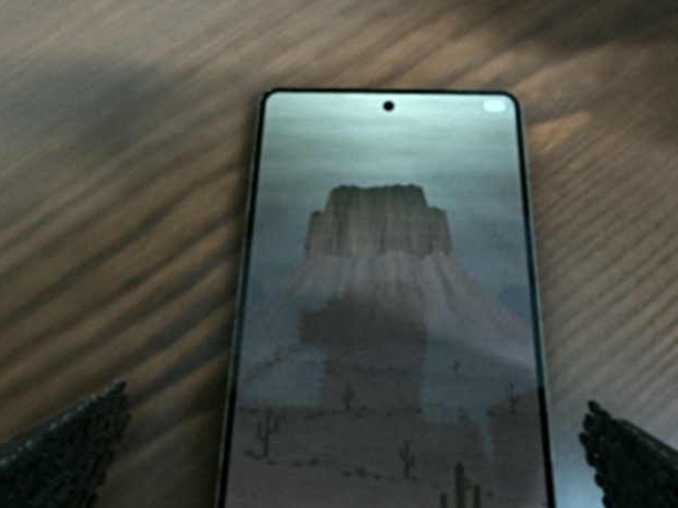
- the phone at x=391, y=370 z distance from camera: 4.1 inches
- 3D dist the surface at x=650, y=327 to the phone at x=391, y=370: 2.8 inches
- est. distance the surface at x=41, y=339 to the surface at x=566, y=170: 6.2 inches
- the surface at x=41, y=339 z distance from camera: 4.7 inches
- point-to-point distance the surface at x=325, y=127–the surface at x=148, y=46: 2.8 inches
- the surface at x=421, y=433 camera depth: 4.0 inches
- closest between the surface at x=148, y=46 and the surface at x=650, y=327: The surface at x=650, y=327
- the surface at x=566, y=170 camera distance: 4.7 inches
